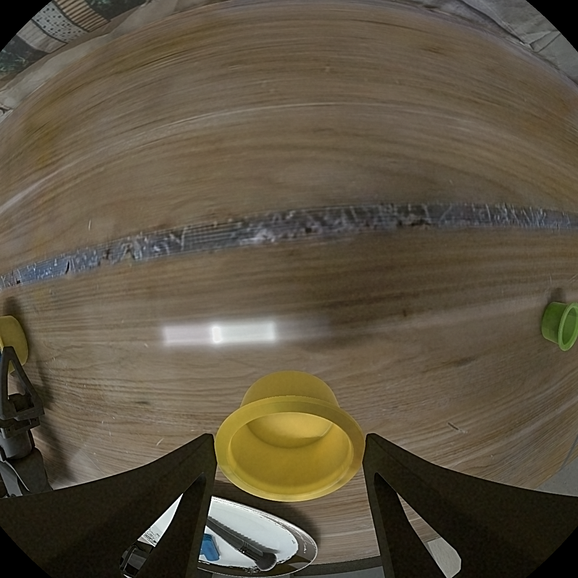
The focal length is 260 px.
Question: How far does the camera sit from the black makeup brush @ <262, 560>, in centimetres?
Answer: 19.6 cm.

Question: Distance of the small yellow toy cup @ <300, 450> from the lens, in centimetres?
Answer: 10.7 cm.

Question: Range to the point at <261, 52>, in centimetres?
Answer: 15.4 cm.

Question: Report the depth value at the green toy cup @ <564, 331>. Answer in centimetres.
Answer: 16.1 cm.

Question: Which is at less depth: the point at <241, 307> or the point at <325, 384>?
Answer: The point at <325, 384>.

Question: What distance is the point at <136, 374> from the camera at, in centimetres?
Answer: 19.1 cm.

